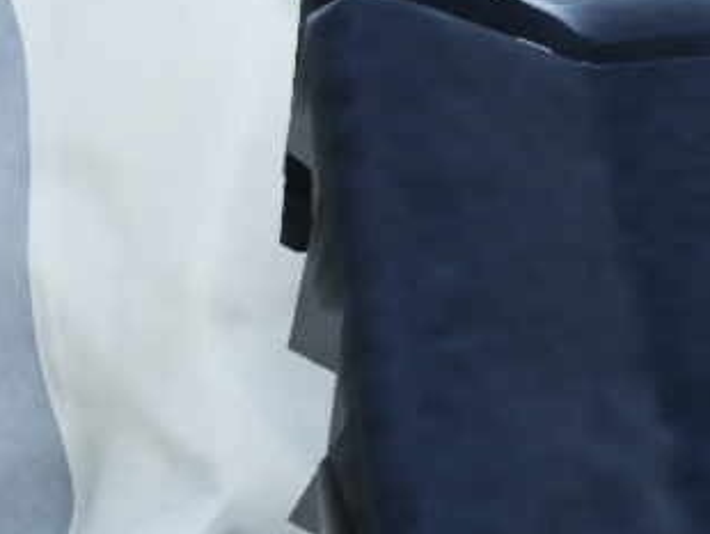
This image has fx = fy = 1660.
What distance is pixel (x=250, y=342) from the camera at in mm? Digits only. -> 368
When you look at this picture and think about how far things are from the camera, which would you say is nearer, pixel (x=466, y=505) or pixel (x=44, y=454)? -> pixel (x=466, y=505)
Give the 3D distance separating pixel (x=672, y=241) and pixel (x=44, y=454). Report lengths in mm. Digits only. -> 238
